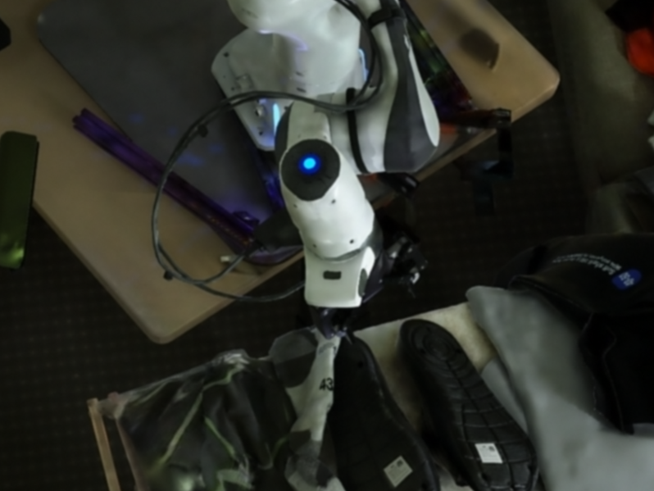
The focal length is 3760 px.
Q: in the picture how much farther away the surface at x=122, y=445 is than the black slipper at x=483, y=441
A: 1.24 m.
Q: Roughly how far is the surface at x=118, y=14 from the surface at x=122, y=445 in the actual scene?
A: 0.90 m.
Q: At what distance from the camera does the surface at x=147, y=152 appear?
A: 4.98 m.
Q: In this picture, how far from the camera is the surface at x=241, y=34?
A: 5.02 m.
